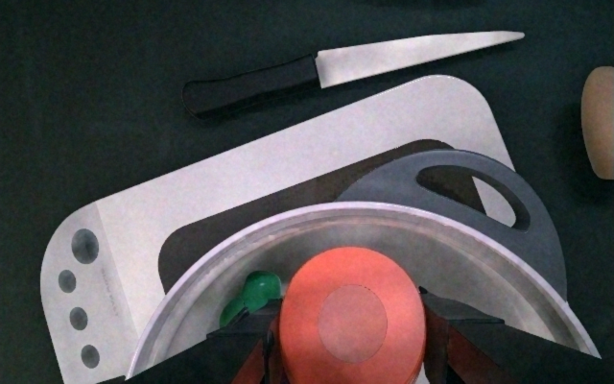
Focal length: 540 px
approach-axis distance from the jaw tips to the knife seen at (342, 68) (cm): 9.4
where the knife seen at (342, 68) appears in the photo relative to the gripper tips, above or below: above
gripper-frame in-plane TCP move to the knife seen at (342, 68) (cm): 0.0 to the left, 4.6 up
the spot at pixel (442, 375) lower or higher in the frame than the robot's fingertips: lower
